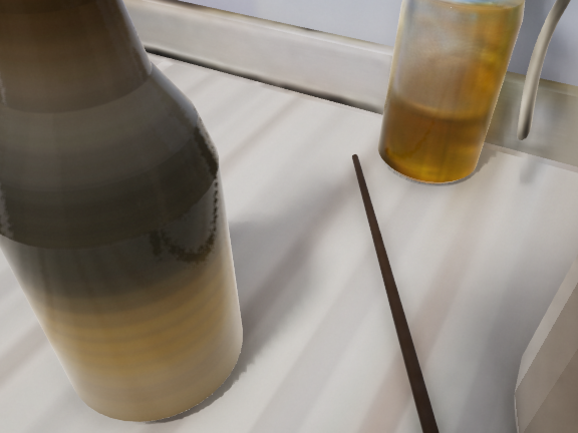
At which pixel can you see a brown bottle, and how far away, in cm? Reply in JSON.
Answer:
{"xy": [138, 175], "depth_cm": 15.8}

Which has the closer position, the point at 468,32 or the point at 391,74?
the point at 468,32

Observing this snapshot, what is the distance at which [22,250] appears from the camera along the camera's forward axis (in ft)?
0.541

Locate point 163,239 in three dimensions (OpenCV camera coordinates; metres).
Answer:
(-0.039, 0.007, 0.169)

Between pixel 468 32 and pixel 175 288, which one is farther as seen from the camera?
pixel 468 32

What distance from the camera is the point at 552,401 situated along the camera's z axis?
0.621ft

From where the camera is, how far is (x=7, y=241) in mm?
166

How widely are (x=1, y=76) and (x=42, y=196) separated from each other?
34 millimetres

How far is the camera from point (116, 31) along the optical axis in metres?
0.151

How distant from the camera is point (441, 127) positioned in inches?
12.56

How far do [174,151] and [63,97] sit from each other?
3.4 cm

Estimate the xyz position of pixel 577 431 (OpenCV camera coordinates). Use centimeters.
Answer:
(9.5, 7.1, 17.4)

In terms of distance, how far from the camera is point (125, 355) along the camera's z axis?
195 mm

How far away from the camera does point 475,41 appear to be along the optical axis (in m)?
0.284

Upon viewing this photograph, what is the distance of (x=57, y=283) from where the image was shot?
0.171 m

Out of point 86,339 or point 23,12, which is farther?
point 86,339

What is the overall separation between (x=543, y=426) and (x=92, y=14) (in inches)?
7.98

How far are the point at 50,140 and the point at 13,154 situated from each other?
0.041 feet

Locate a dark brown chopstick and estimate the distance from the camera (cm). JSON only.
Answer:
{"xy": [400, 320], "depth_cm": 26.1}
